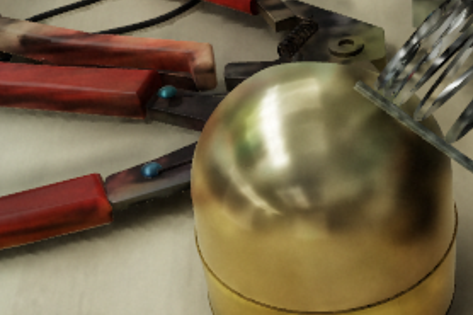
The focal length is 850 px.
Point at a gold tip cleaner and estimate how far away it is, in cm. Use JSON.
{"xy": [346, 288], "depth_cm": 19.2}
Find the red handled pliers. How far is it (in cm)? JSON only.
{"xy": [68, 215], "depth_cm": 26.0}
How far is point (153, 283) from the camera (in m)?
0.245
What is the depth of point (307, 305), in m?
0.196
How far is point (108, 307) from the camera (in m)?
0.241
